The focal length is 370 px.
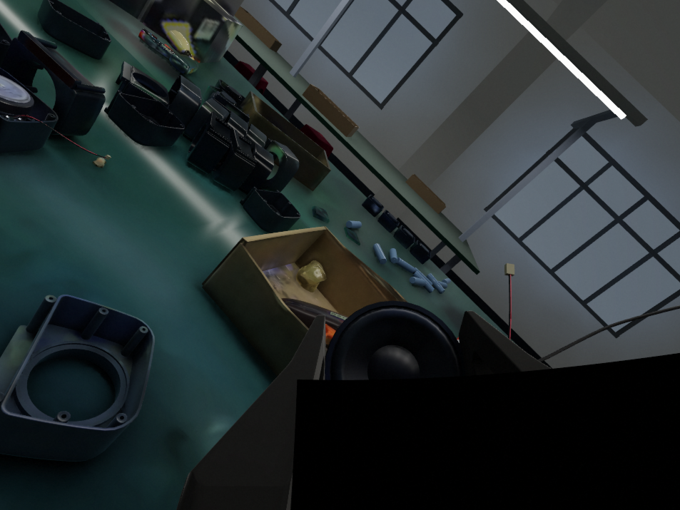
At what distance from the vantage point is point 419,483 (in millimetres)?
21

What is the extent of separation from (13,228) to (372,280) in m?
0.369

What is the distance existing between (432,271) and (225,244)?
860mm

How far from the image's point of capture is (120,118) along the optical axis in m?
0.466

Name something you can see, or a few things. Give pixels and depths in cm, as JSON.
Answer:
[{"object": "dark housing", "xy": [107, 344], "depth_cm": 24.5}, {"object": "black housing", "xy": [132, 119], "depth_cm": 46.2}]

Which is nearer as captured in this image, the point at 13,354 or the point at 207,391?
the point at 13,354

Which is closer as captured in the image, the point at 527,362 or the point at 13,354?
the point at 527,362

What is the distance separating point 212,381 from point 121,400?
0.079 metres

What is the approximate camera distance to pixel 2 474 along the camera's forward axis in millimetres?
175

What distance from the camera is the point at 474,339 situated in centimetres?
12.4

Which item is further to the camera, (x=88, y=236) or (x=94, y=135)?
(x=94, y=135)

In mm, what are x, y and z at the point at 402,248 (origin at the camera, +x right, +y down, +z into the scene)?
(189, -19, 1113)

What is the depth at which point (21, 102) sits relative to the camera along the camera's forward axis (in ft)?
1.032

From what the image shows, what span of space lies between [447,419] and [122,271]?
346 millimetres

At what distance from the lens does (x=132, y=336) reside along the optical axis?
0.248m

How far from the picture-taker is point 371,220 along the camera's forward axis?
1094 mm

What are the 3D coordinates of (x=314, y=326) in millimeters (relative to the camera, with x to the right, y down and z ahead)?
(-9, 25, 126)

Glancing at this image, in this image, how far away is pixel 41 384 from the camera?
0.212 metres
